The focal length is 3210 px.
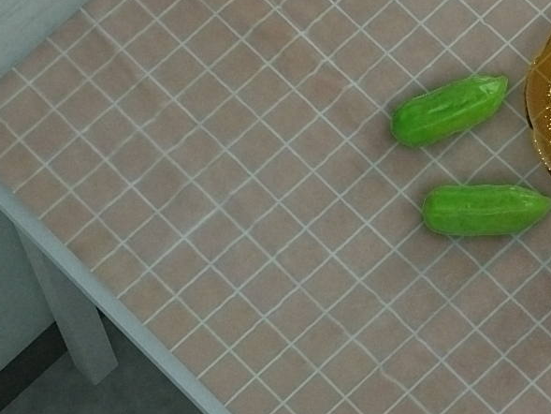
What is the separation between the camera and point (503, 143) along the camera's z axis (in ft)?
10.61

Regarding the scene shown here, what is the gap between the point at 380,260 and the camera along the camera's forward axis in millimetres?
3203

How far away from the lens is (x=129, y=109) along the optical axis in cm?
328.0

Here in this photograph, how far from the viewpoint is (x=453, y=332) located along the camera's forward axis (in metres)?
3.17

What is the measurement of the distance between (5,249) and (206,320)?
0.51m

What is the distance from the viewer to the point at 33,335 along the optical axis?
12.799 ft

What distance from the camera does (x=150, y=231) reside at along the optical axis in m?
3.23

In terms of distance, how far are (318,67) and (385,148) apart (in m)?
0.11

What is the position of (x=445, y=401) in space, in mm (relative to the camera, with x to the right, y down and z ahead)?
(167, 190, 3146)

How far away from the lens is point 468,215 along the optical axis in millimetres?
3167

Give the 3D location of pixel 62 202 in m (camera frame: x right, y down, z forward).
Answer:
(-0.215, -0.004, 3.249)

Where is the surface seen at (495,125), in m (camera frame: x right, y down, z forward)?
(0.222, -0.083, 3.244)

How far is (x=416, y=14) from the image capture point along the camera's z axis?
3.29m

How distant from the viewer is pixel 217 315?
319.5 cm
